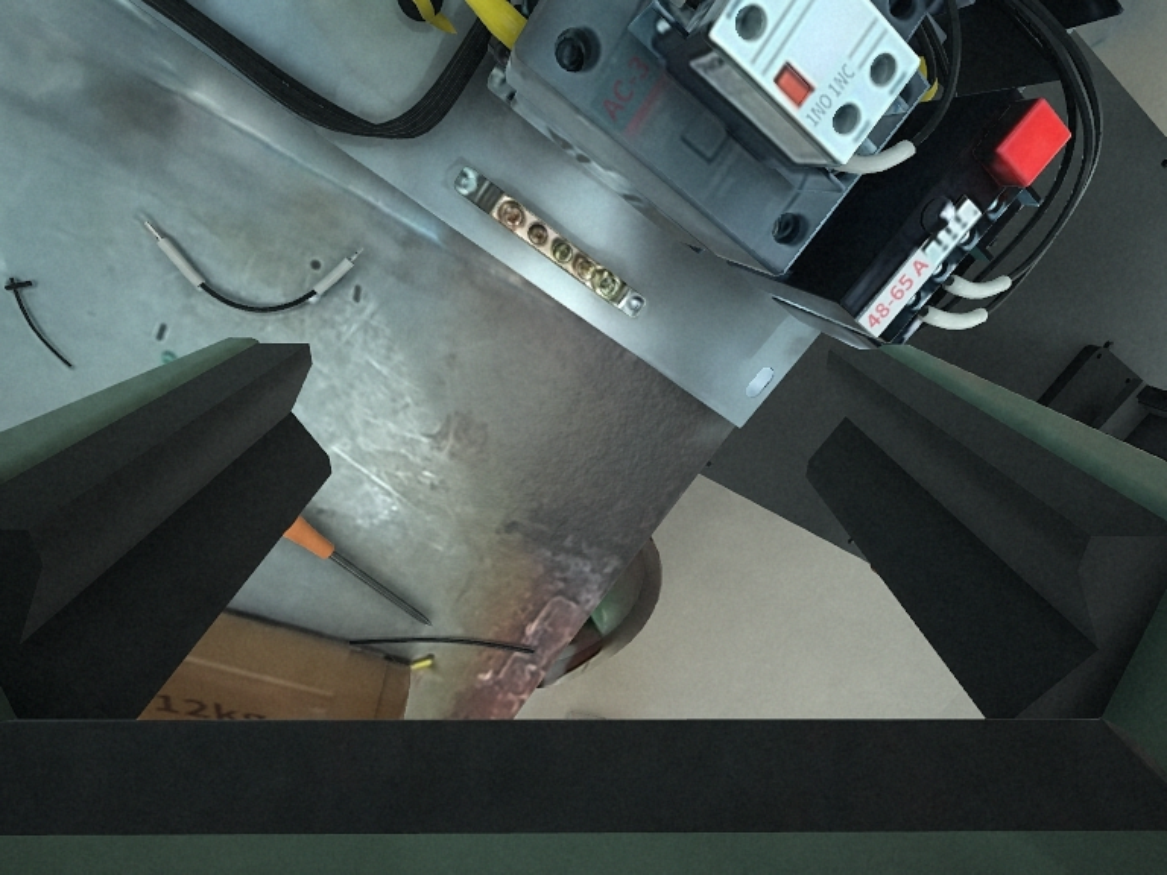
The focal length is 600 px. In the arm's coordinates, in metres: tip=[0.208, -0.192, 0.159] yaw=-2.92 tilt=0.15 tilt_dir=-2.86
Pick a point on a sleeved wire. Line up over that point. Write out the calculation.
Sleeved wire: pixel (324, 281)
Where the gripper would land: (512, 256)
Offset right in the image ~ -0.081 m
Offset up in the image ~ -0.010 m
Image right, in the arm's axes = (cos(yaw), sin(yaw)) = (cos(-2.92), sin(-2.92)) = (-0.976, -0.220)
Image up, in the arm's axes = (-sin(yaw), cos(yaw)) = (0.220, -0.976)
Move = offset right * image right + offset up * image up = -0.081 * (-0.976, -0.220) + (-0.010) * (0.220, -0.976) = (0.077, 0.028) m
New position = tip + move = (0.208, -0.192) + (0.077, 0.028) = (0.285, -0.164) m
Distance to move = sqrt(0.077**2 + 0.028**2) = 0.082 m
Already lined up (within 0.02 m)? 0.082 >= 0.02, so no
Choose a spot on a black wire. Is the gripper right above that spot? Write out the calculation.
Black wire: pixel (909, 151)
Where the gripper would land: (512, 256)
Offset right in the image ~ 0.088 m
Offset up in the image ~ 0.040 m
Image right, in the arm's axes = (cos(yaw), sin(yaw)) = (cos(-2.92), sin(-2.92)) = (-0.976, -0.220)
Image up, in the arm's axes = (-sin(yaw), cos(yaw)) = (0.220, -0.976)
Move = offset right * image right + offset up * image up = 0.088 * (-0.976, -0.220) + 0.040 * (0.220, -0.976) = (-0.077, -0.058) m
New position = tip + move = (0.208, -0.192) + (-0.077, -0.058) = (0.131, -0.250) m
Distance to move = sqrt((-0.077)**2 + (-0.058)**2) = 0.096 m
Lined up (within 0.02 m)? 0.096 >= 0.02, so no
